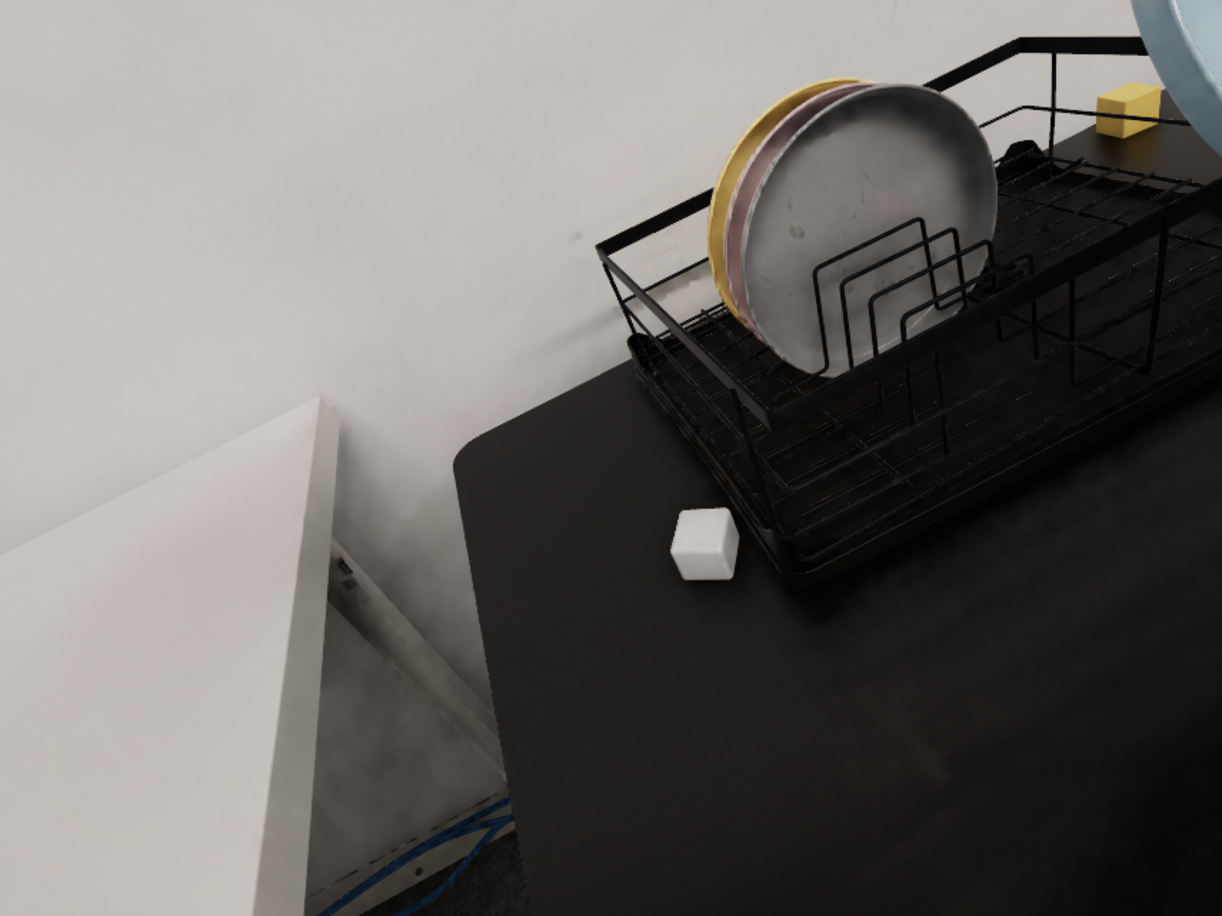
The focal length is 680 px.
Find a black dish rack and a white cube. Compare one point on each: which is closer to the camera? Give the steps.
Black dish rack: pixel (1109, 276), depth ~ 46.8 cm
White cube: pixel (695, 533), depth ~ 39.5 cm
Depths: 39.5 < 46.8
Closer: white cube
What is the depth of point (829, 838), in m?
0.277
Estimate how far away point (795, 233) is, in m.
0.431
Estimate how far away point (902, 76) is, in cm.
65.2
